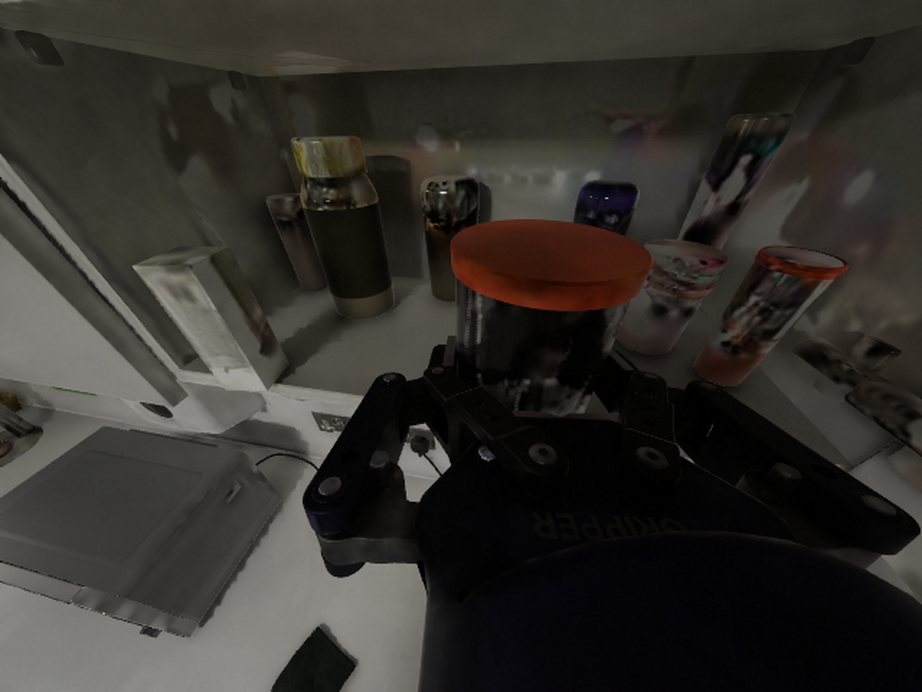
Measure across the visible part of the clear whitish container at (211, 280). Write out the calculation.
Real size ≈ 5.9 cm
Edges: (154, 294), (222, 238)
Size in pixels = √((222 - 154)² + (294 - 238)²) = 88 px
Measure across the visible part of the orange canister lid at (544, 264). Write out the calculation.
Real size ≈ 6.5 cm
Edges: (451, 256), (648, 274)
Size in pixels = √((648 - 451)² + (274 - 256)²) = 198 px
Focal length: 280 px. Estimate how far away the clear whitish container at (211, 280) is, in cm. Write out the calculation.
Distance = focal length · real size / size in pixels = 280 · 5.9 / 88 = 18.8 cm
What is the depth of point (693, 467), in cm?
7.4
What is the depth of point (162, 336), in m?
0.262
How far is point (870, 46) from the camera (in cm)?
20.9
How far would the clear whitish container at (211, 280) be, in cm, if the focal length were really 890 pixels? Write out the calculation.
Distance = focal length · real size / size in pixels = 890 · 5.9 / 88 = 59.7 cm
